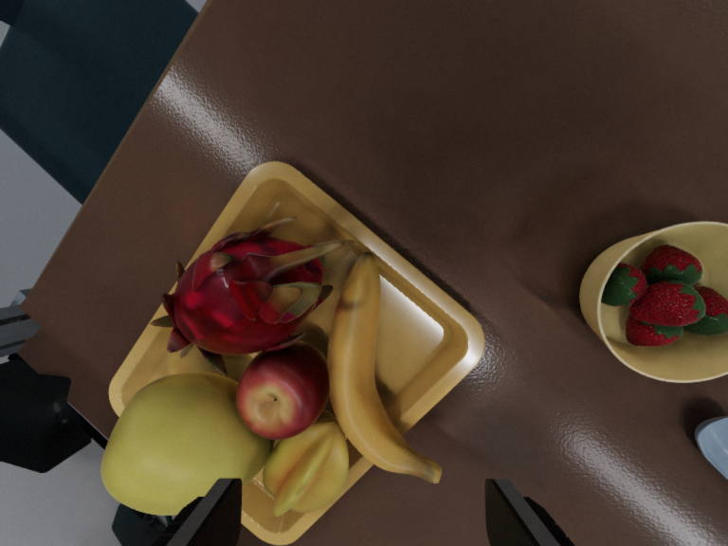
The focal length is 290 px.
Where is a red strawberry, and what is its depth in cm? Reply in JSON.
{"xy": [653, 309], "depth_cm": 21.0}
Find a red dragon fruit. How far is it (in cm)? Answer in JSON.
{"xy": [219, 301], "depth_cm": 19.6}
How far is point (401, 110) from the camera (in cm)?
25.7
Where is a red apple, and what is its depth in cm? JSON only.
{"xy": [283, 391], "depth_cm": 22.8}
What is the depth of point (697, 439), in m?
0.24
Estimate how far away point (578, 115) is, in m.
0.24
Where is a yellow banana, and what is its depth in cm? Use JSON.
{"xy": [349, 364], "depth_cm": 24.5}
